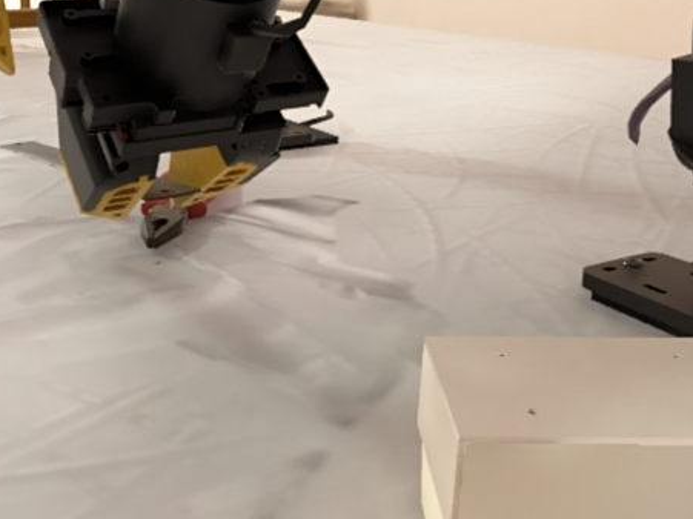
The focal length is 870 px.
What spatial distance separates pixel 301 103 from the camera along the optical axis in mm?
339

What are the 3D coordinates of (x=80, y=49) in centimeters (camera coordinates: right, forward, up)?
(-10.0, 31.4, 7.9)

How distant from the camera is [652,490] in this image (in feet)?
0.881

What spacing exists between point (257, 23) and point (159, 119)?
0.170 feet

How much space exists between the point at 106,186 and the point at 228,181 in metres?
0.069

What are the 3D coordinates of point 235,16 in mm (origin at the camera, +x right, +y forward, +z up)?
(-38, 287, 83)

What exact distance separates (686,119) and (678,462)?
0.759 ft

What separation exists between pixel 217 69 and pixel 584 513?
18.7 cm

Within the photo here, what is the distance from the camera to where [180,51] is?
0.296m

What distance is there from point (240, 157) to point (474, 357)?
4.78 inches

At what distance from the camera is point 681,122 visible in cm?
44.8

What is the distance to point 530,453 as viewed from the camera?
0.262m

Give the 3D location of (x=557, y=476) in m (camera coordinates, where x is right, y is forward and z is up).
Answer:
(0.060, 0.265, -0.062)

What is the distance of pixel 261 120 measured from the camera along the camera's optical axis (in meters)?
0.347

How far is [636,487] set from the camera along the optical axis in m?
0.268

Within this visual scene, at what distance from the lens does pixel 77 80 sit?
303 mm

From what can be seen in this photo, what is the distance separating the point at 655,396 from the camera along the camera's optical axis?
0.937 feet

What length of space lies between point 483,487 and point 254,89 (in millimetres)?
164
